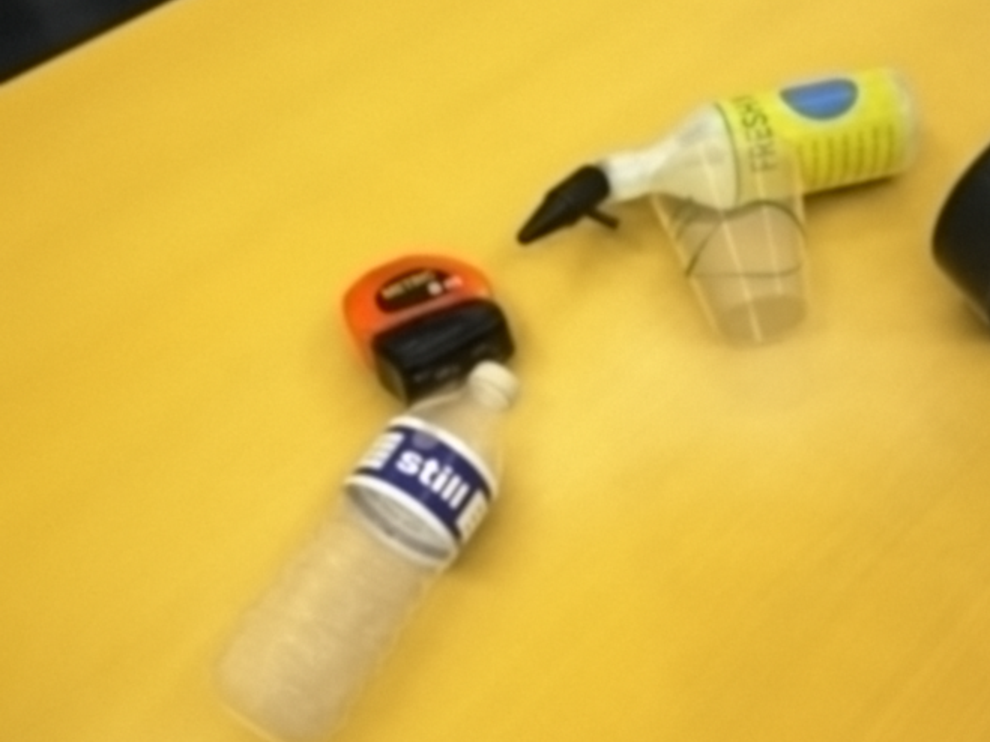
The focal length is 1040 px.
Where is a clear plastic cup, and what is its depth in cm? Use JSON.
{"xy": [709, 193], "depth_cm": 56.2}
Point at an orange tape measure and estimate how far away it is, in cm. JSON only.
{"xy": [436, 337], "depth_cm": 54.2}
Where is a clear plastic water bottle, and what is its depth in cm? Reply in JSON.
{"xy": [326, 664], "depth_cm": 42.2}
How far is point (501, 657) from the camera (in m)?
0.473
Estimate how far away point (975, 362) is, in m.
0.561
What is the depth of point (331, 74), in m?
0.788
